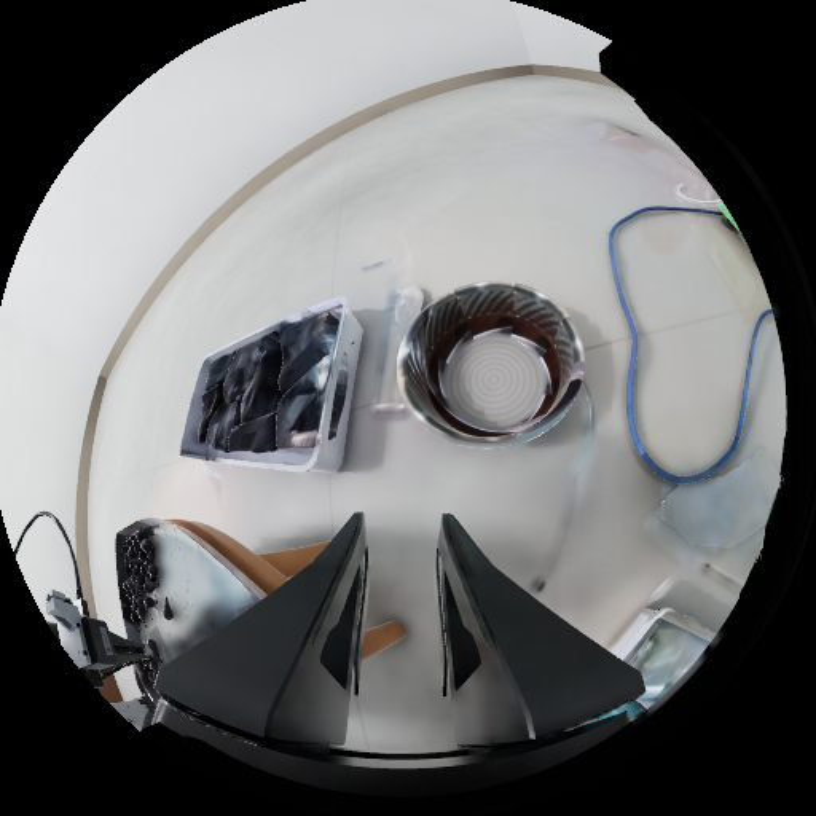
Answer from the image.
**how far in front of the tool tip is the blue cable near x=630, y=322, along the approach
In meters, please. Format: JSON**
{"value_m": 0.196}

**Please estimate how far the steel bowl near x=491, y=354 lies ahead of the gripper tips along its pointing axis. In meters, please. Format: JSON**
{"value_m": 0.234}

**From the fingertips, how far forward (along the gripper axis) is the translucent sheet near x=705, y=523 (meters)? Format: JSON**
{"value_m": 0.025}

